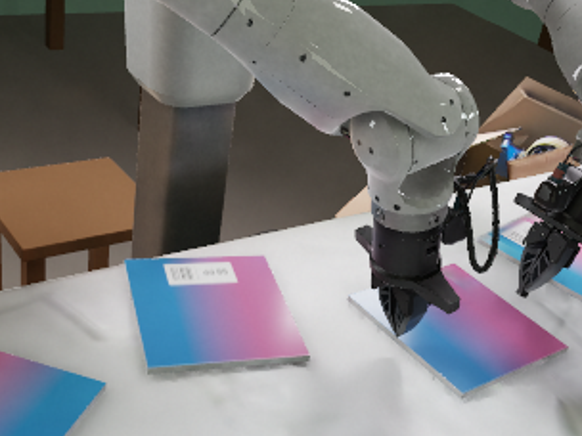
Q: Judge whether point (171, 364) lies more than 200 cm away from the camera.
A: no
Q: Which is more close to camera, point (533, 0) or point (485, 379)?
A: point (485, 379)
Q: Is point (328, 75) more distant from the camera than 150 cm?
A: no
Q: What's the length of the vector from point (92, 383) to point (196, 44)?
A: 46.3 cm
